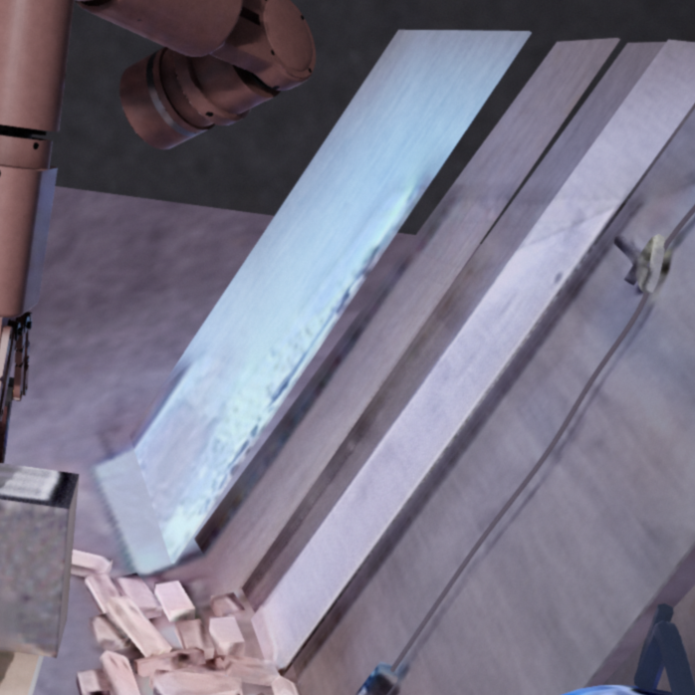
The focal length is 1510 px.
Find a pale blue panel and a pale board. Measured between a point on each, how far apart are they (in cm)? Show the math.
Pale blue panel: at (293, 272), depth ≈ 259.6 cm
Pale board: at (286, 631), depth ≈ 232.6 cm
Difference across the image ≈ 58.2 cm
Depth difference = 259.6 − 232.6 = 27.0 cm
Straight-line distance = √(difference across the image² + depth difference²) = √(58.2² + 27.0²) = 64.2 cm
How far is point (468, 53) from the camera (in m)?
2.310
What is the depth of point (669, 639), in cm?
135.4
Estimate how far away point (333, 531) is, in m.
2.308
